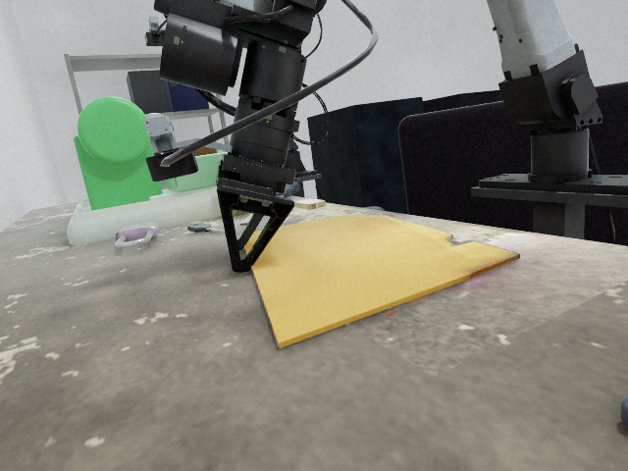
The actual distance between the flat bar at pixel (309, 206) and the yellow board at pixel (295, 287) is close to 36.0 cm.
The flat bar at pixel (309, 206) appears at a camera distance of 65.7 cm.
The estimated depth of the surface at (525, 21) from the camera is 43.7 cm.
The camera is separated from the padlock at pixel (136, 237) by 56.7 cm.
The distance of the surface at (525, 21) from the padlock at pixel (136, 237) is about 54.4 cm.
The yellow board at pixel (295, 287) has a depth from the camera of 30.7 cm.
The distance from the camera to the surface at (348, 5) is 33.9 cm.
